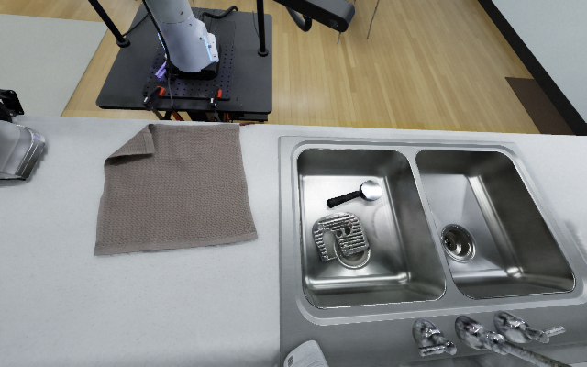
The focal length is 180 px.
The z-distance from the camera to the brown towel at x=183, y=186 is 45.7 cm.
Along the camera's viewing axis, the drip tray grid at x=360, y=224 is 59.0 cm out.
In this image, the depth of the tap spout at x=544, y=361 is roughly 28.0 cm.
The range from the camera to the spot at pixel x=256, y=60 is 76.6 cm.
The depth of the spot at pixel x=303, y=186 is 62.1 cm.
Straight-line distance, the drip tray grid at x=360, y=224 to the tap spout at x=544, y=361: 38.3 cm.
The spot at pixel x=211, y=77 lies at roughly 67.8 cm from the camera.
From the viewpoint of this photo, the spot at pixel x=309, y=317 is 38.2 cm away.
